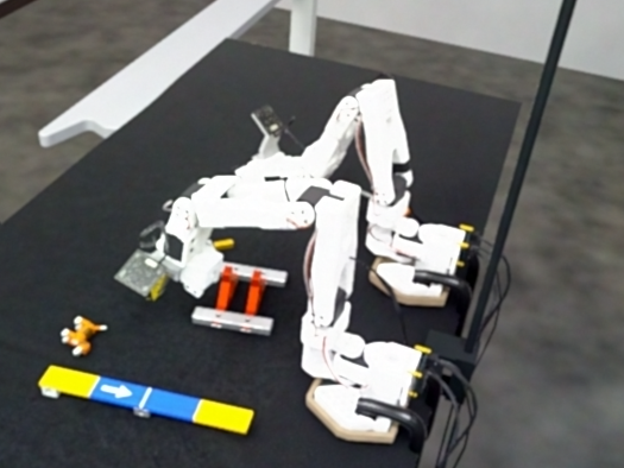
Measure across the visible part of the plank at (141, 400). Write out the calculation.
Physical size ≈ 23.0 cm
Opposite edges: (42, 378), (248, 425)
Apparent size = sqrt((248 - 42)^2 + (425 - 378)^2) = 211 px
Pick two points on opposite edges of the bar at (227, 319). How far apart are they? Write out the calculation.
Physical size ≈ 9.7 cm
Opposite edges: (193, 314), (272, 327)
Apparent size = sqrt((272 - 193)^2 + (327 - 314)^2) = 80 px
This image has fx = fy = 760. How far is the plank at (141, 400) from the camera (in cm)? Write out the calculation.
Distance from the camera = focal length * physical size / apparent size = 760 * 23.0 / 211 = 82.8 cm
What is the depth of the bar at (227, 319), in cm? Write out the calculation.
Distance from the camera = focal length * physical size / apparent size = 760 * 9.7 / 80 = 92.1 cm
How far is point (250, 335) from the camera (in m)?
0.92
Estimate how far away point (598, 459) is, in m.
1.75
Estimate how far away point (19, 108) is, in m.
2.78
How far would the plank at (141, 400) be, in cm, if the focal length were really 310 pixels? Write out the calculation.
Distance from the camera = focal length * physical size / apparent size = 310 * 23.0 / 211 = 33.8 cm
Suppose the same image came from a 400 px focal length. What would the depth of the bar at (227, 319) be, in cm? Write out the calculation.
Distance from the camera = focal length * physical size / apparent size = 400 * 9.7 / 80 = 48.5 cm
